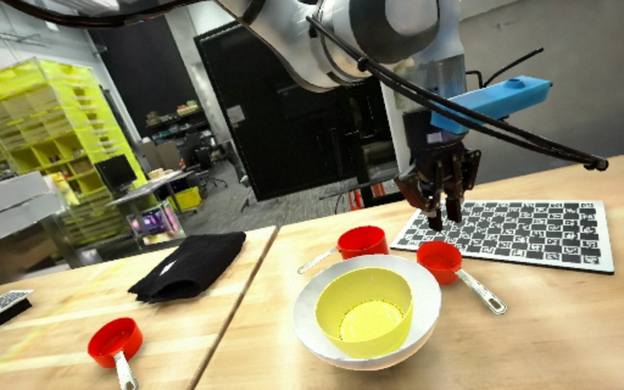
Check whether the red scooper at pixel column 357, row 244 lies at a greater depth than the point at column 479, row 31.
a. Yes
b. No
Answer:
b. No
Check whether the red measuring cup at pixel column 445, row 257 lies at a greater depth than the yellow bowl at pixel column 373, row 304.
a. Yes
b. No
Answer:
a. Yes
Check whether the point at column 12, row 312 lies at a greater depth than the point at column 18, row 372.
a. No
b. Yes
Answer:
b. Yes
Check whether the point at column 551, row 63 lies at a greater depth than the black folded cloth at pixel column 182, row 269.
a. Yes
b. No
Answer:
a. Yes
Check whether the point at column 14, row 311 lies at a greater depth than the point at column 489, row 293.
a. No
b. Yes
Answer:
b. Yes
Distance of the point at column 510, row 157 from the lens?
a. 135 inches
b. 32 inches
c. 66 inches
Answer:
b. 32 inches
For the log: distance between the point at column 510, row 157 and the point at column 12, row 312?
a. 29 inches
b. 55 inches
Answer:
b. 55 inches
